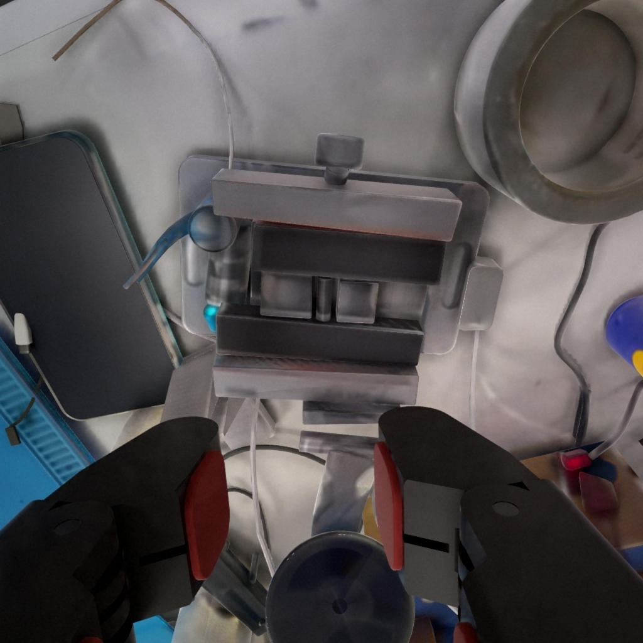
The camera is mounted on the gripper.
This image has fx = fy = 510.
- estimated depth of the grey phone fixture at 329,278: 9.4 in
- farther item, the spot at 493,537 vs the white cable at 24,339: the white cable at 24,339
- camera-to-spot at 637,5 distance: 8.4 in
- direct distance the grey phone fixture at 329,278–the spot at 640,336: 6.9 in
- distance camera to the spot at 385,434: 6.5 in
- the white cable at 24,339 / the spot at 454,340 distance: 9.8 in
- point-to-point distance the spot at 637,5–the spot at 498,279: 5.2 in
